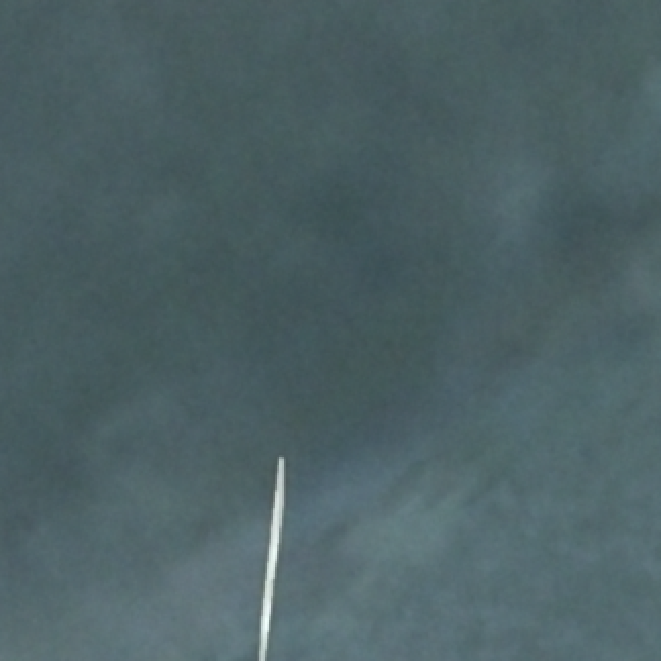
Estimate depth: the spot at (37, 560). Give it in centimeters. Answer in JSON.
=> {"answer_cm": 14.7}
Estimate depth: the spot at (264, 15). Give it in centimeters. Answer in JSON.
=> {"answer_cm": 14.4}
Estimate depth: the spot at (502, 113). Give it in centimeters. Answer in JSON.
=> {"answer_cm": 14.8}
